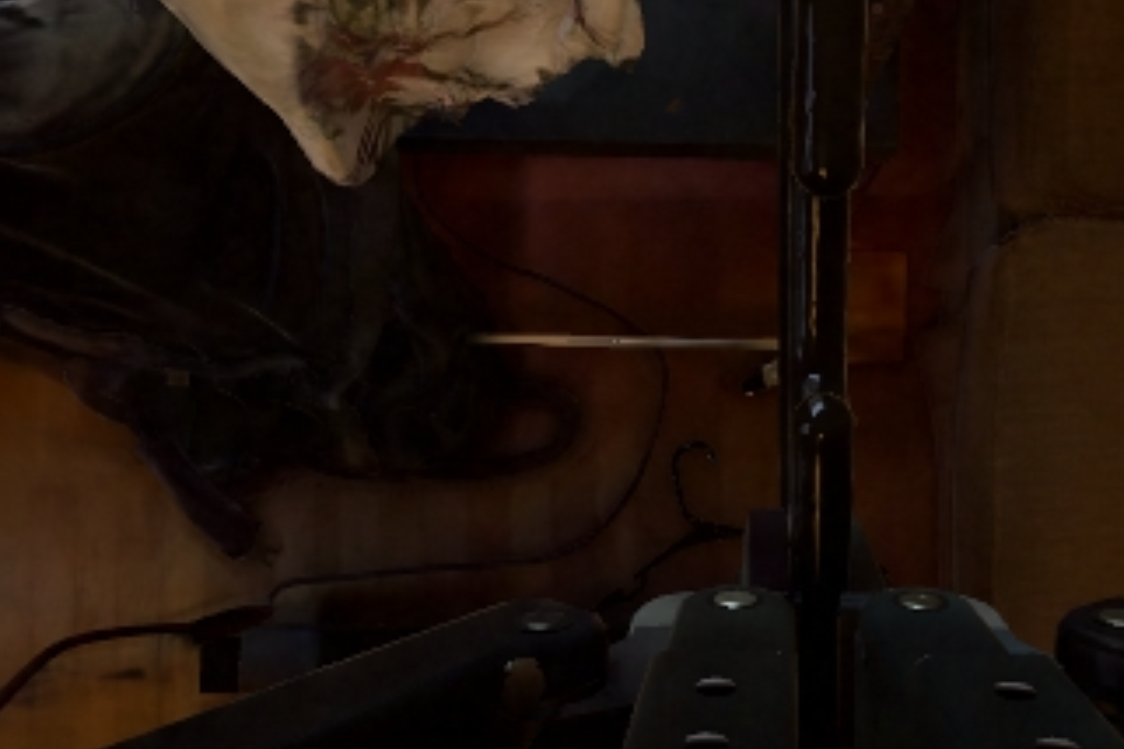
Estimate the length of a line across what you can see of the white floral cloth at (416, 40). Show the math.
Physical size ≈ 24.8 cm
Edges: (203, 48), (643, 32)
Apparent size = √((643 - 203)² + (48 - 32)²) = 440 px
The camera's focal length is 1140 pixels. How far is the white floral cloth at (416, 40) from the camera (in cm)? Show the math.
Distance from the camera = focal length × physical size / apparent size = 1140 × 24.8 / 440 = 64.3 cm
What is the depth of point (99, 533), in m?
1.386
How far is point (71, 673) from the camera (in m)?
1.372
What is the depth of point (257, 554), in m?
1.388
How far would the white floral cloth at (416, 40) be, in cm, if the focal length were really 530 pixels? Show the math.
Distance from the camera = focal length × physical size / apparent size = 530 × 24.8 / 440 = 29.9 cm
